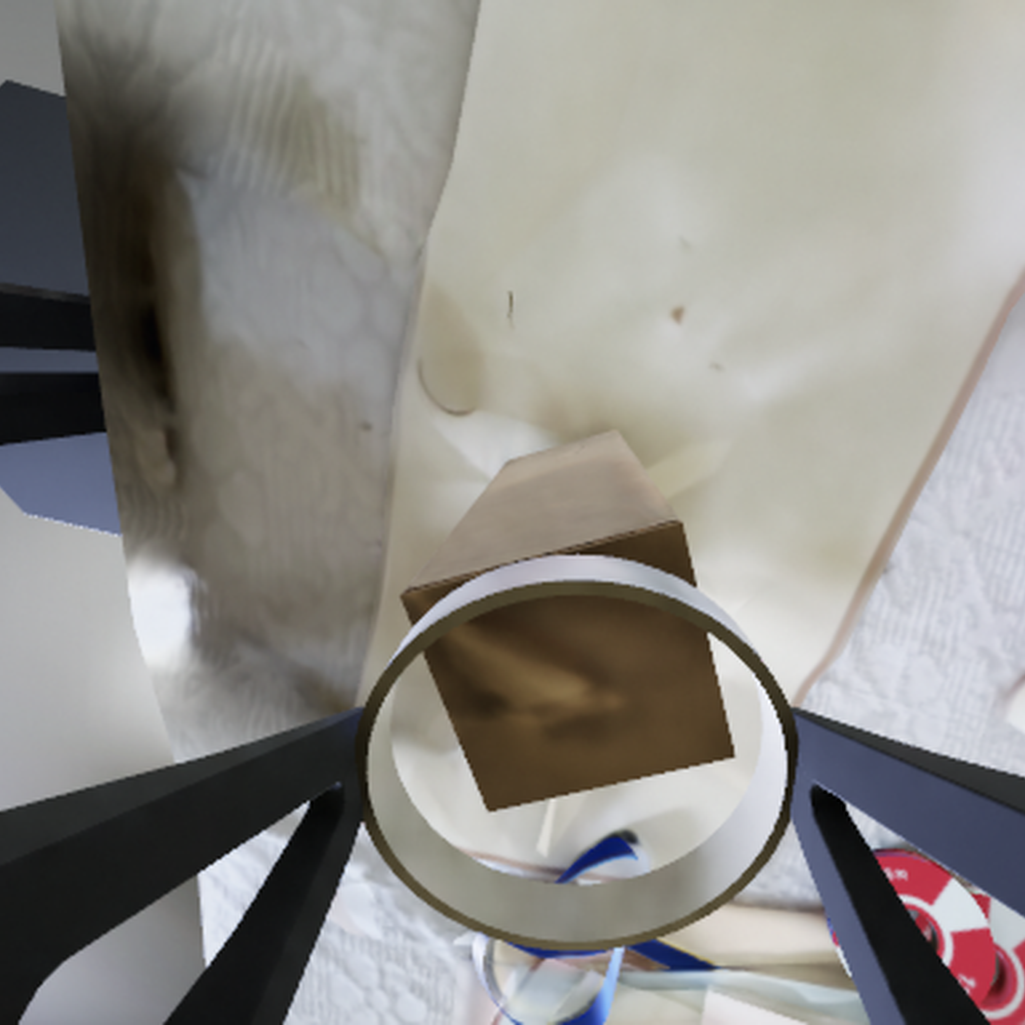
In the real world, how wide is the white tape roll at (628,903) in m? 0.079 meters
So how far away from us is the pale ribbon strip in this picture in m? 0.350 meters
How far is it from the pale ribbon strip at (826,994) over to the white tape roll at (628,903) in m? 0.391 meters
